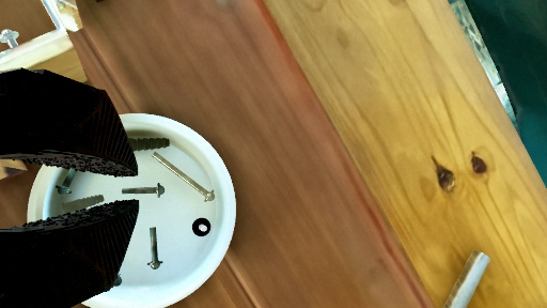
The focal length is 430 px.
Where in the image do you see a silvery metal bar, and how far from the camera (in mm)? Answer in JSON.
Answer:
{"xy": [471, 281], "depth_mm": 490}

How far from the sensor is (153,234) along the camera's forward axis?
9.21 inches

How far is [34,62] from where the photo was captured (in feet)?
0.568

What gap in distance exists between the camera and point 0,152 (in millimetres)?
106

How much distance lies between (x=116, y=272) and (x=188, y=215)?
8.4 centimetres

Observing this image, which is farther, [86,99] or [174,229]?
[174,229]

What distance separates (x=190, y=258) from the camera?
243 mm

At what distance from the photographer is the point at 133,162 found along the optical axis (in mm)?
188

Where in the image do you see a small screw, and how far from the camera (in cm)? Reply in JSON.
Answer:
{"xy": [157, 189], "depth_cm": 23.2}

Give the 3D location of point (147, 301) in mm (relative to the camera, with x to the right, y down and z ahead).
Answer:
(-65, 76, 222)

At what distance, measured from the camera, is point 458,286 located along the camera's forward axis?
0.493 meters

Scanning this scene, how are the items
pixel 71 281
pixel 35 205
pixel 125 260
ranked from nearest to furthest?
pixel 71 281, pixel 35 205, pixel 125 260

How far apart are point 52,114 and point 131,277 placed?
0.132m

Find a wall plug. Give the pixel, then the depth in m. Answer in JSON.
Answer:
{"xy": [137, 145], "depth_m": 0.232}

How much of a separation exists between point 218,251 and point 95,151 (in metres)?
0.104

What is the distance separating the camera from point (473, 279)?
0.491 m

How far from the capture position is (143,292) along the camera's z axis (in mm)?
231

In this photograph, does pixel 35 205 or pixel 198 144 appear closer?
pixel 35 205

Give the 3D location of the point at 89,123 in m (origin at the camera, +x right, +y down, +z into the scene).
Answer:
(-0.065, -0.011, 0.149)
